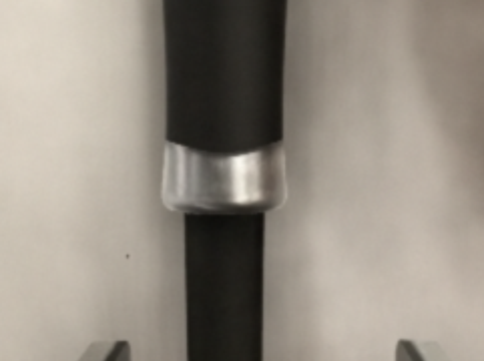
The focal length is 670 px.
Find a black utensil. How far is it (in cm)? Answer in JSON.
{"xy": [215, 95], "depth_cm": 12.2}
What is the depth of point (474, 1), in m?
0.152
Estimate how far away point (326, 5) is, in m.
0.151
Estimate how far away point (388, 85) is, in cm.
15.2
